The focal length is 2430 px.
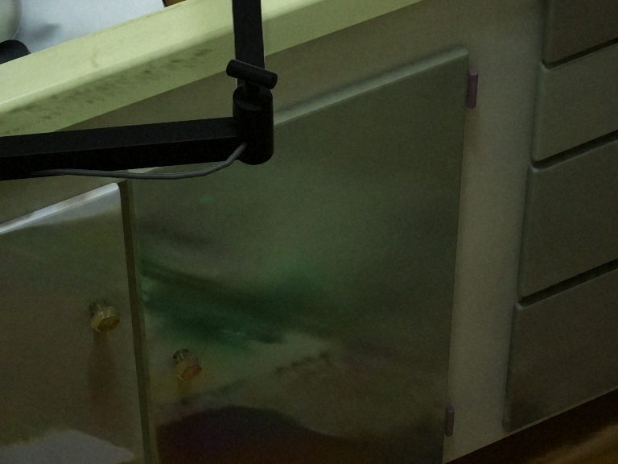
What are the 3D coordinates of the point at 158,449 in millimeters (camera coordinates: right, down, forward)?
(-156, 225, 2509)

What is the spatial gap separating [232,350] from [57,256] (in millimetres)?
286

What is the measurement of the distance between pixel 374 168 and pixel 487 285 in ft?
1.03

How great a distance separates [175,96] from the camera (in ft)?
7.08

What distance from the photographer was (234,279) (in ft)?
7.76

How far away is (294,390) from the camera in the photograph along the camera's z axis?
2.55 meters

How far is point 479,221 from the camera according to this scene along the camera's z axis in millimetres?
2515

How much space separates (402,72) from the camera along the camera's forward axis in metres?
2.27

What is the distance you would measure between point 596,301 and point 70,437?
640 mm

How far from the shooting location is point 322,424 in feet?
8.59

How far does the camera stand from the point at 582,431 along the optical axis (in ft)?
9.69

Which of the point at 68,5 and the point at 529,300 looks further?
the point at 529,300

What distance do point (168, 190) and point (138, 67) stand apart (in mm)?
176

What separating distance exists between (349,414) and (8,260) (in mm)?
564

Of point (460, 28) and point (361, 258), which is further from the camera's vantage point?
point (361, 258)

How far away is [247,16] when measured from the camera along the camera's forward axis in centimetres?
157.6

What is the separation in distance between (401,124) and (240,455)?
1.526 ft

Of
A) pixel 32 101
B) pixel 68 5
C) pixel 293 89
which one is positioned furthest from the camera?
pixel 68 5

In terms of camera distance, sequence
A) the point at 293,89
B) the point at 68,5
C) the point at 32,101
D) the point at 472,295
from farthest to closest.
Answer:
the point at 472,295
the point at 68,5
the point at 293,89
the point at 32,101

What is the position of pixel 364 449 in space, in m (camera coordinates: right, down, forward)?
(0.061, 0.241, 2.694)

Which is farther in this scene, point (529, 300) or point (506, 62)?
point (529, 300)

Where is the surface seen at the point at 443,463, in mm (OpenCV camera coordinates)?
(157, 269, 2826)

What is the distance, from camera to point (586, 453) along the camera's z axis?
9.623 feet
